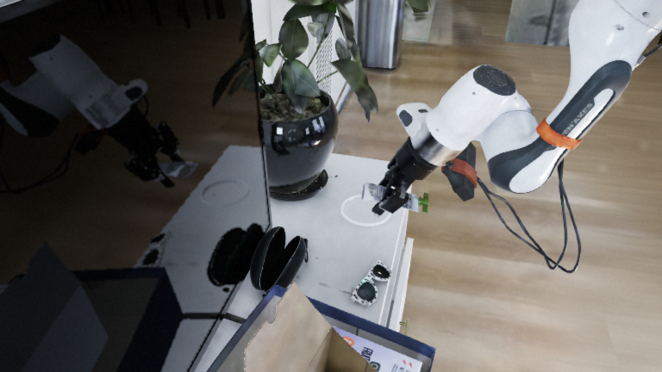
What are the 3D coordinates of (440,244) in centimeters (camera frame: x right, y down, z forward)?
(43.0, 23.1, 204.2)

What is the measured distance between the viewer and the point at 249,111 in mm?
908

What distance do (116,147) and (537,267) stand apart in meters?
1.747

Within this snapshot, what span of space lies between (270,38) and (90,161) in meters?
1.281

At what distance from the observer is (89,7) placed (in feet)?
1.587

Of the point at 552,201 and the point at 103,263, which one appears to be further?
the point at 552,201

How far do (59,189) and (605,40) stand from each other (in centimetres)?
68.3

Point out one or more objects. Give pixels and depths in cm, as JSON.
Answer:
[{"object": "dark plant pot", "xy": [296, 118], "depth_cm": 118.5}, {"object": "open black glasses case", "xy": [264, 271], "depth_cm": 103.0}]

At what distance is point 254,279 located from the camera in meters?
0.959

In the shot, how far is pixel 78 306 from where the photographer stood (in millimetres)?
520

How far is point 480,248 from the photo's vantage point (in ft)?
6.657

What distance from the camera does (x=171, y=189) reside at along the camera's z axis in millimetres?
673

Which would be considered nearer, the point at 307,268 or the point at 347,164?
the point at 307,268

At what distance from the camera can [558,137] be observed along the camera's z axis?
0.760 metres

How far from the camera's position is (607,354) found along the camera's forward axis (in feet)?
5.314

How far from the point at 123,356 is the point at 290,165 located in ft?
2.031

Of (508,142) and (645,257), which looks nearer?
(508,142)

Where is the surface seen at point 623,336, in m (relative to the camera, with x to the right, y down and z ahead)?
(0.942, 0.484, 1.681)
